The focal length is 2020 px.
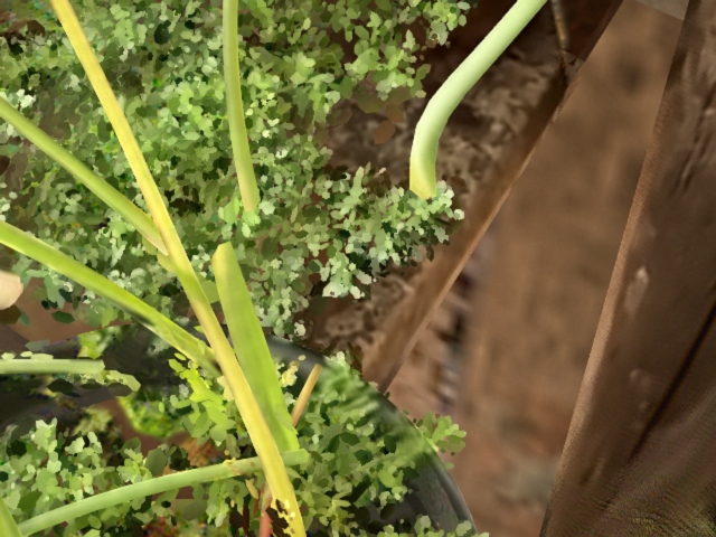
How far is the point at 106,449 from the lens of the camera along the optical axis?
510mm

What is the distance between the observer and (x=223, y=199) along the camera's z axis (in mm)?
615

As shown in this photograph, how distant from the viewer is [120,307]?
0.440 m

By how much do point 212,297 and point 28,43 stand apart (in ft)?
0.563

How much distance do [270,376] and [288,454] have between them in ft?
0.062

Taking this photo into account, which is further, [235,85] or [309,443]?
[309,443]

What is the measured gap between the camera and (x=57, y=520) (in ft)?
1.426

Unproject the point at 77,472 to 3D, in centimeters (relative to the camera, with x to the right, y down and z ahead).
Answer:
(-6.2, 4.5, 44.9)

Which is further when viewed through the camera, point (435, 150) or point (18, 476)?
point (18, 476)

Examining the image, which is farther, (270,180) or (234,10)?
(270,180)

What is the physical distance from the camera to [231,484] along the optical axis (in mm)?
486

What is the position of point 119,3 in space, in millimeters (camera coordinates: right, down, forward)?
(-66, -74, 563)

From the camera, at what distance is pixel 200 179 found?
53.1cm

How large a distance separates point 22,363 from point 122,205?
0.215ft

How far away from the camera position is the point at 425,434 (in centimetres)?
49.4

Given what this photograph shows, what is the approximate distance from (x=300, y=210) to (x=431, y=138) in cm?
21.4

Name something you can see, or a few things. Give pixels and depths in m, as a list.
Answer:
- black pot [253, 455]: 0.482 m

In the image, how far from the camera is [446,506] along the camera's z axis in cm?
48.2
